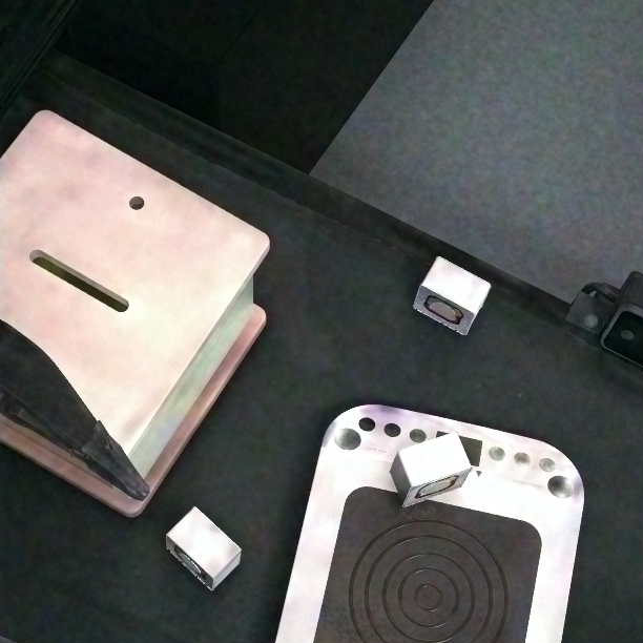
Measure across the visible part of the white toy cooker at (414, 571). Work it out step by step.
Real span ~ 15.5 cm
Endpoints: (297, 545), (567, 605)
Span in the image = sqrt((567 - 297)**2 + (605 - 545)**2) = 277 px
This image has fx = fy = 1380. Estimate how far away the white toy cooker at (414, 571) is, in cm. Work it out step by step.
Distance = focal length * real span / span in the image = 1380 * 15.5 / 277 = 77.2 cm
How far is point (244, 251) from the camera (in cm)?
73.9
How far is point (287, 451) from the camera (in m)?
0.819
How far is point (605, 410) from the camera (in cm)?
85.1
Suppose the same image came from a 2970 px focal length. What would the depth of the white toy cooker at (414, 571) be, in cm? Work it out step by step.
Distance = focal length * real span / span in the image = 2970 * 15.5 / 277 = 166.2 cm
